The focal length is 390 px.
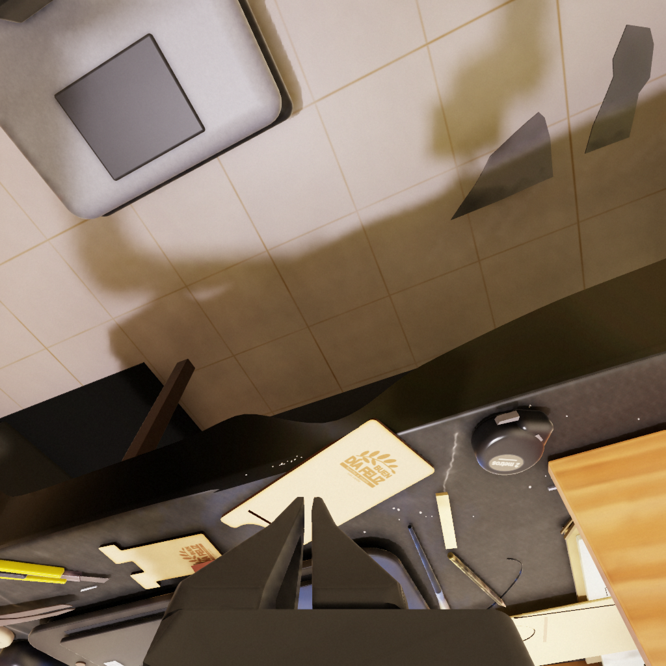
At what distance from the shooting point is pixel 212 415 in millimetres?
1291

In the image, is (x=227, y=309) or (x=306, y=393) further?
(x=306, y=393)

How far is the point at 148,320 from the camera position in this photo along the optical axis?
110.2 cm

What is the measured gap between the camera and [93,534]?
383 mm

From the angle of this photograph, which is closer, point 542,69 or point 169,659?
point 169,659

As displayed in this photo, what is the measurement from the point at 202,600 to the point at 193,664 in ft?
0.036

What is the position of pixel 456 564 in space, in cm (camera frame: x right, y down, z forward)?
(12.7, 23.7, 40.2)

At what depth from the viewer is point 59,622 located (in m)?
0.448

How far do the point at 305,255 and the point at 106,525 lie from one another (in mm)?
750

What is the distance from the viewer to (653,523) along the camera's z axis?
0.890ft

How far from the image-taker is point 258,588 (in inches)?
3.23

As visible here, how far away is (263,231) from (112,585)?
2.487ft

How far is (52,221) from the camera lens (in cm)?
95.4

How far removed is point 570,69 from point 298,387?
1020 mm

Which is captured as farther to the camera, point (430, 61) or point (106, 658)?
point (430, 61)

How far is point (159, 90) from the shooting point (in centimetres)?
64.2

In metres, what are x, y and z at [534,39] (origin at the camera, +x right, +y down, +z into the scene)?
(0.397, -0.579, 0.771)

